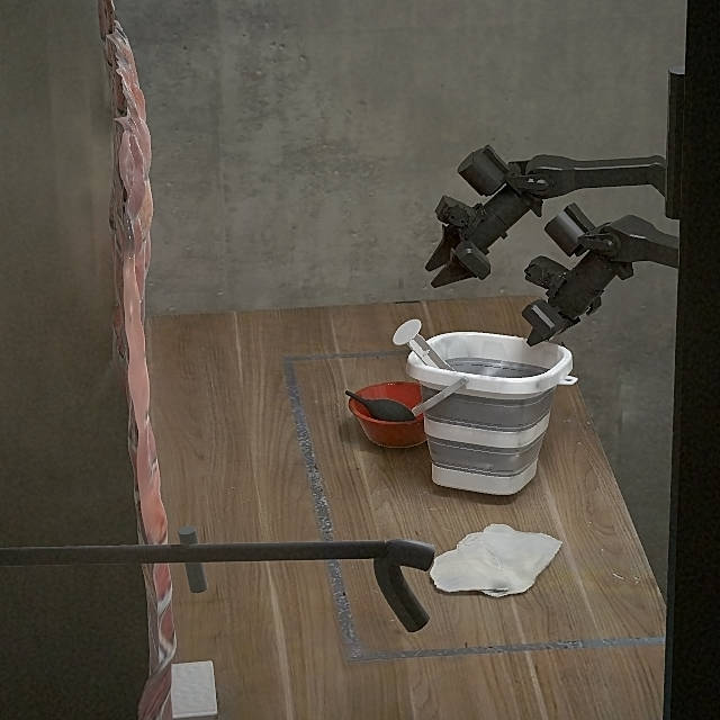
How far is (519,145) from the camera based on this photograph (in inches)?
193.95

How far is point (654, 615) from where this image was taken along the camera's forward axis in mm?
3938

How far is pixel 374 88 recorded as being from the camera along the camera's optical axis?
4.857m

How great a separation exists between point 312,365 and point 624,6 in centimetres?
84.6

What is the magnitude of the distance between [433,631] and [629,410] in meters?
1.341

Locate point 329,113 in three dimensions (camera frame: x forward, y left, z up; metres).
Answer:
(4.866, 0.055, 0.439)

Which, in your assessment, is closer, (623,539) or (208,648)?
(208,648)

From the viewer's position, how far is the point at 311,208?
4.932 meters

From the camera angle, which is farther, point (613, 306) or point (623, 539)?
point (613, 306)

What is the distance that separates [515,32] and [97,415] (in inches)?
41.00

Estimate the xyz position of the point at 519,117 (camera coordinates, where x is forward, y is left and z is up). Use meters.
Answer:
(4.906, -0.285, 0.434)

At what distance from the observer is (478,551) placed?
4.076m

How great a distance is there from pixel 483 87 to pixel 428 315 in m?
0.422

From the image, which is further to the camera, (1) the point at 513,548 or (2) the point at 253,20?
(2) the point at 253,20

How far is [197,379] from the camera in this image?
470.9 centimetres

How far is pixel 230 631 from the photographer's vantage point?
3919mm

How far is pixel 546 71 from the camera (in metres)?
4.877
